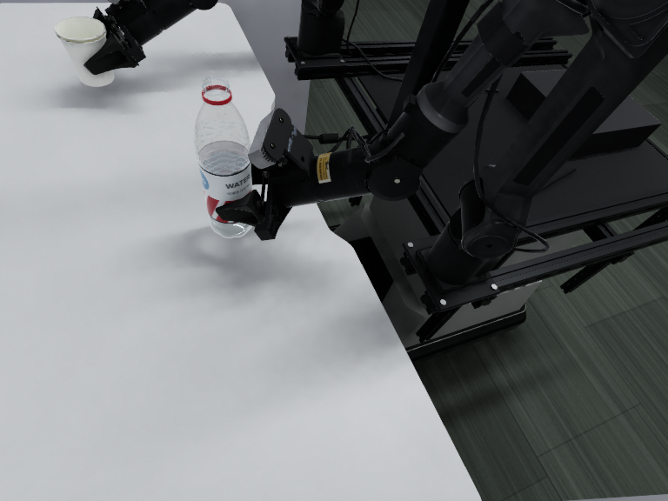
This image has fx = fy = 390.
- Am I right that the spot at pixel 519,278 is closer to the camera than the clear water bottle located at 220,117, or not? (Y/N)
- N
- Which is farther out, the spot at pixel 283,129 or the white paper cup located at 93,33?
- Between the spot at pixel 283,129 and the white paper cup located at 93,33, the greater distance from the camera belongs to the white paper cup located at 93,33.
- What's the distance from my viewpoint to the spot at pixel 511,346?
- The camera is separated from the spot at pixel 511,346 by 1434 mm.
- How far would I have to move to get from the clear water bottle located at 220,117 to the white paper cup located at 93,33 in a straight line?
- The straight-line distance between the clear water bottle located at 220,117 and the white paper cup located at 93,33 is 446 mm.
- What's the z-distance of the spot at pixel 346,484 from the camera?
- In camera coordinates, the spot at pixel 346,484 has a depth of 439 mm.
